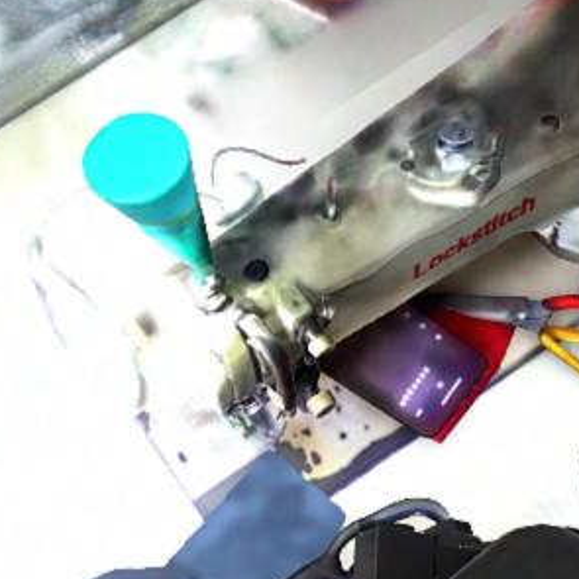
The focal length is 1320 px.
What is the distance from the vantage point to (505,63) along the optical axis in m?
0.97

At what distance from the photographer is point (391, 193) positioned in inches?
36.59

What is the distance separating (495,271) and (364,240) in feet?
0.96

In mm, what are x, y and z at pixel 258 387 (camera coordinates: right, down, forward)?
(-23, 71, 958)

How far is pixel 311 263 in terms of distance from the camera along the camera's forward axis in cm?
91.0

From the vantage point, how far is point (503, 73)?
962mm

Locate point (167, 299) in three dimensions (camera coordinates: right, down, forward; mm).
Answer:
(-85, 7, 922)

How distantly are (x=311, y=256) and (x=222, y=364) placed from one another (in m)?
0.10

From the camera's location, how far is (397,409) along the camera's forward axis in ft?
3.68

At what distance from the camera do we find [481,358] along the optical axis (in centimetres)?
113.5

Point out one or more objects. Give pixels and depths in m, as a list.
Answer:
- turquoise thread cone [163,195]: 0.742 m

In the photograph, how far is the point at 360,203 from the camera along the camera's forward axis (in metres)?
0.93

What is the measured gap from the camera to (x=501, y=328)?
1.15 m

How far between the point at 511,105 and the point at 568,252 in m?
0.25
